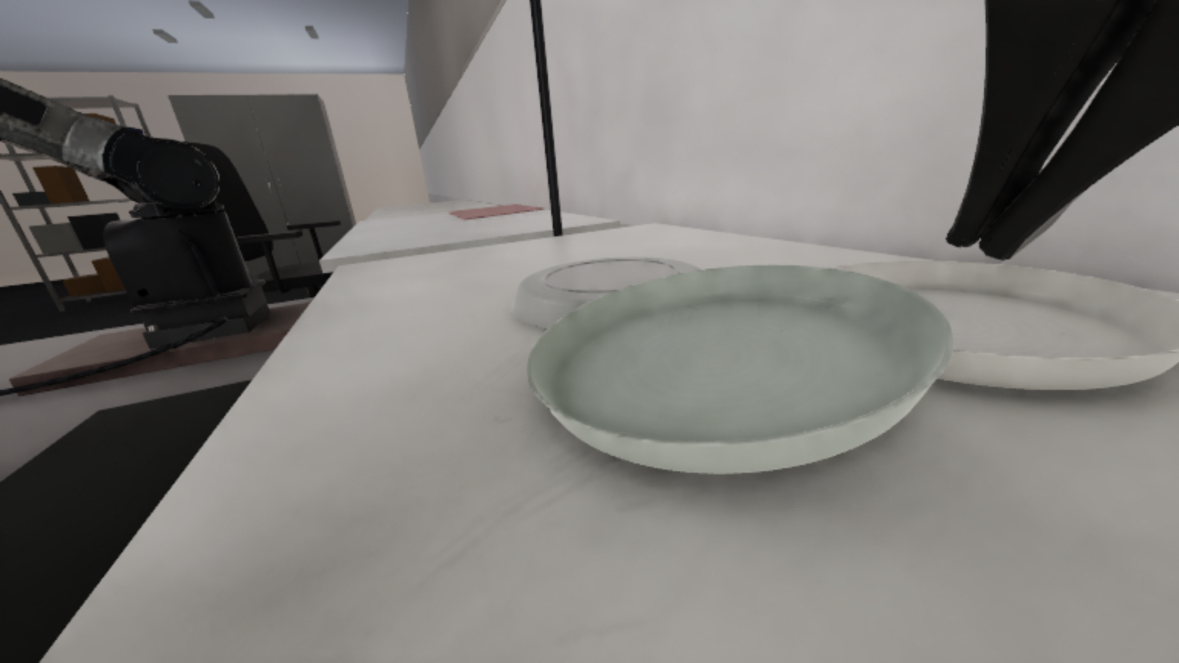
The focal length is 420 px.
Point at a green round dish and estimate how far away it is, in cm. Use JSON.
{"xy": [777, 347], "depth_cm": 20.9}
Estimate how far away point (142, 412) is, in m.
0.32
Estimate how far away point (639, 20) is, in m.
0.80
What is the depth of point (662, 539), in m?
0.13
